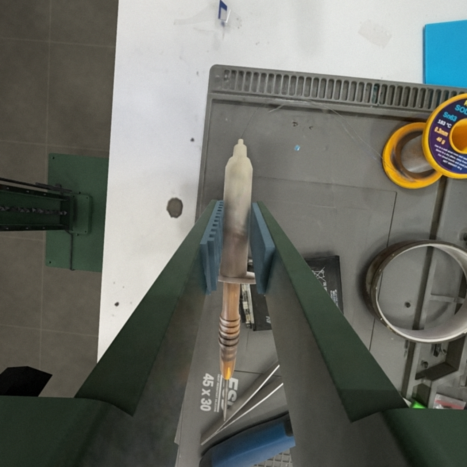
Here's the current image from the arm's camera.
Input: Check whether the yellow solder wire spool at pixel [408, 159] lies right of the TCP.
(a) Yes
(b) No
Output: (a)
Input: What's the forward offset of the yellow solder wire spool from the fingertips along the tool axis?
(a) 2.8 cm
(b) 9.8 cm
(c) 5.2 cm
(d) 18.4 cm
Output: (c)
